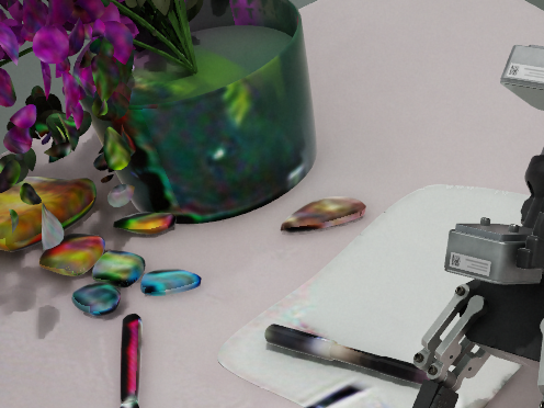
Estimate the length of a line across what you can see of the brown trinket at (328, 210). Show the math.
Physical size ≈ 5.9 cm
Edges: (281, 223), (363, 202)
Size in the image = √((363 - 281)² + (223 - 202)²) = 85 px
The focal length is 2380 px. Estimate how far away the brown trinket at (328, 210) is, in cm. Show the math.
Distance from the camera = focal length · physical size / size in the image = 2380 · 5.9 / 85 = 165.2 cm
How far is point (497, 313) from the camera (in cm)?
133.6
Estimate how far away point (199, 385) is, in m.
1.519
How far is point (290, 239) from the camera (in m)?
1.641
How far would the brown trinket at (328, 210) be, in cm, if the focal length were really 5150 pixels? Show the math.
Distance from the camera = focal length · physical size / size in the image = 5150 · 5.9 / 85 = 357.5 cm
